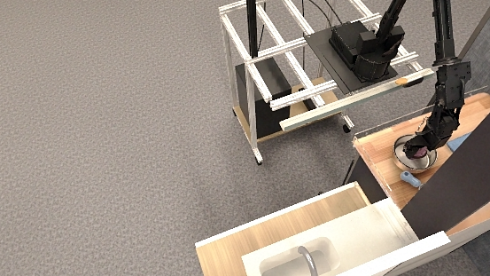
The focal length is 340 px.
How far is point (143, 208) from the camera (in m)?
1.470
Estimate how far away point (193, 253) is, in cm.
135.8
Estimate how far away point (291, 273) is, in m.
0.810
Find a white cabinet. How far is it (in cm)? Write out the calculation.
Pixel: (204, 242)
Opposite edges: (195, 244), (351, 183)
Size in the image = √((351 - 195)² + (244 - 183)²) = 168 px
Actual size ≈ 45.4 cm
Distance = focal length · actual size / size in the image = 340 · 45.4 / 168 = 91.9 cm
